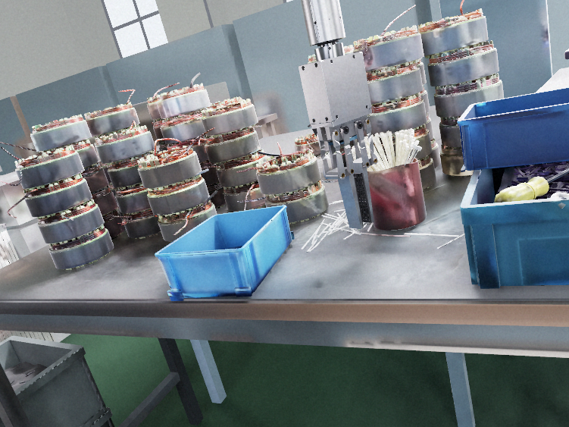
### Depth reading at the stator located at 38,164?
914 mm.

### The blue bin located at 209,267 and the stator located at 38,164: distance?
481 mm.

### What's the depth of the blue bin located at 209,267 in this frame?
654 mm.

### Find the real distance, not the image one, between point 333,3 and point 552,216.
346 mm.

